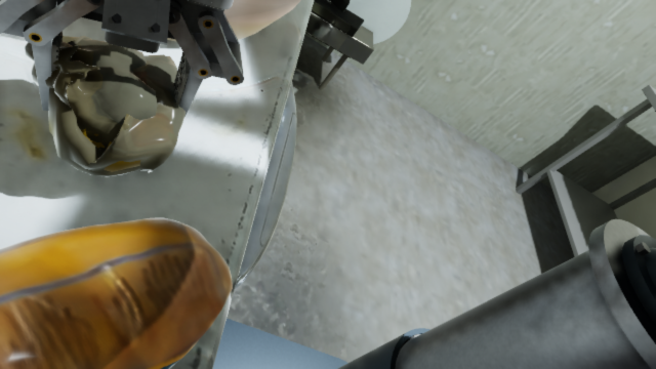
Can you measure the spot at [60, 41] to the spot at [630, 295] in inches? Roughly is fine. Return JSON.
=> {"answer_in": 17}
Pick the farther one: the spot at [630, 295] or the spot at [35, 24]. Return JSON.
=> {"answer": "spot at [630, 295]"}
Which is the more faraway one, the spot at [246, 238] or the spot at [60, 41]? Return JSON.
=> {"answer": "spot at [246, 238]"}
